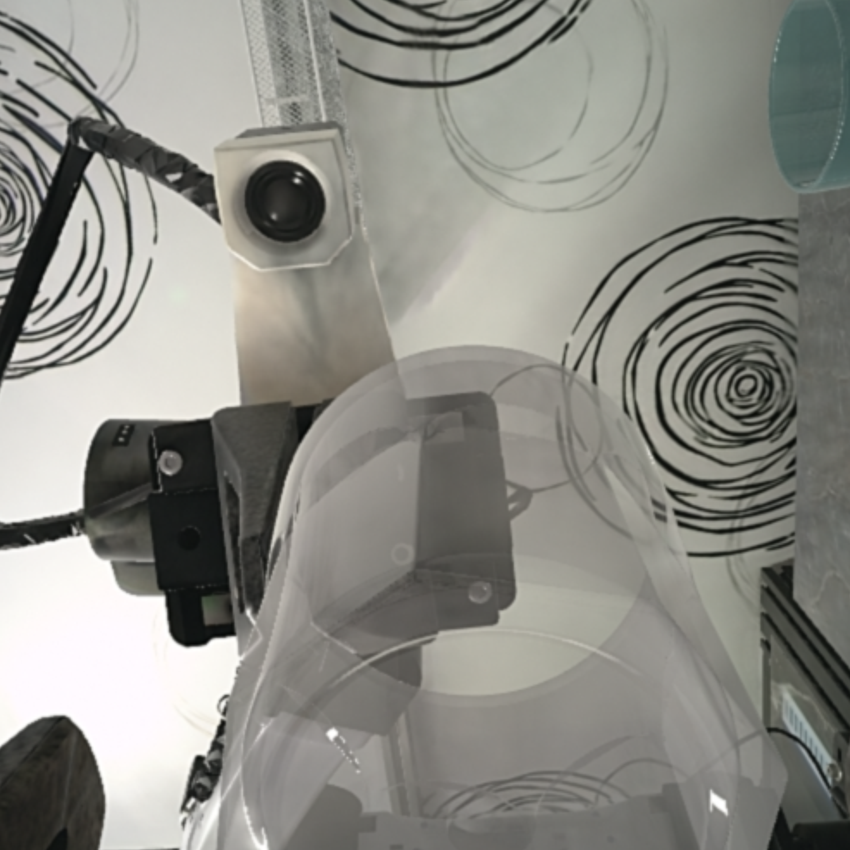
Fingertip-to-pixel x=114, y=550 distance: 9.9 inches.
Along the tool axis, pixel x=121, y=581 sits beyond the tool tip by 7.5 inches.
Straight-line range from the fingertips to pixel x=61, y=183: 10.8 inches.
